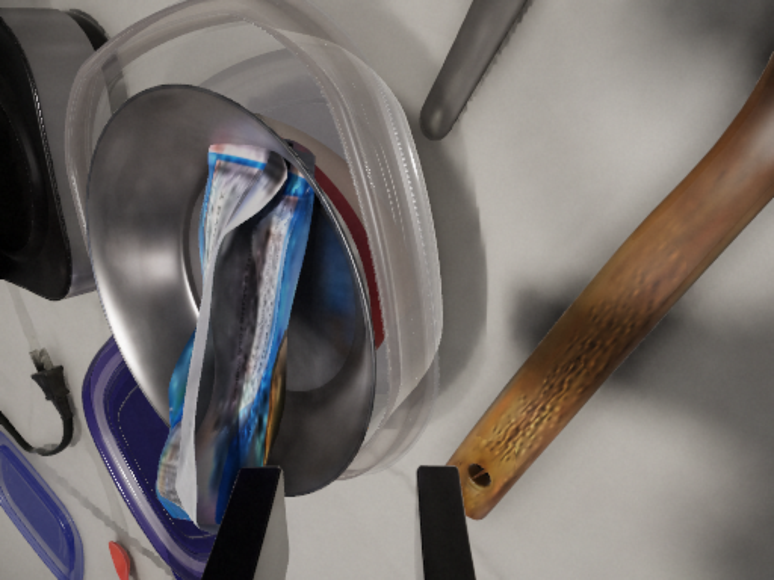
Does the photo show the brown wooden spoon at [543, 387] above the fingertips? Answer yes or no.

Yes.

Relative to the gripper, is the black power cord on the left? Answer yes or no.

Yes.

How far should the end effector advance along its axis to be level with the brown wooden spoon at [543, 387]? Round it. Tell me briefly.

8 cm forward.

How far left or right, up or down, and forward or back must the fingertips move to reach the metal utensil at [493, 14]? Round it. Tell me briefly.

Estimate: 4 cm right, 8 cm up and 11 cm forward.

